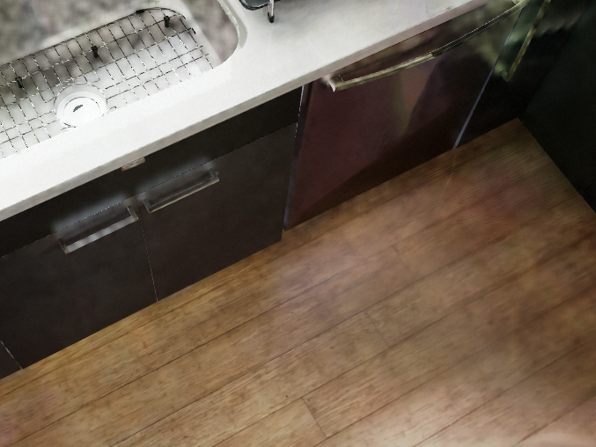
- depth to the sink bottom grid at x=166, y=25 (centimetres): 201
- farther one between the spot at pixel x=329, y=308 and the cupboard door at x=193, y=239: spot at pixel x=329, y=308
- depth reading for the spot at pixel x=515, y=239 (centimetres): 259
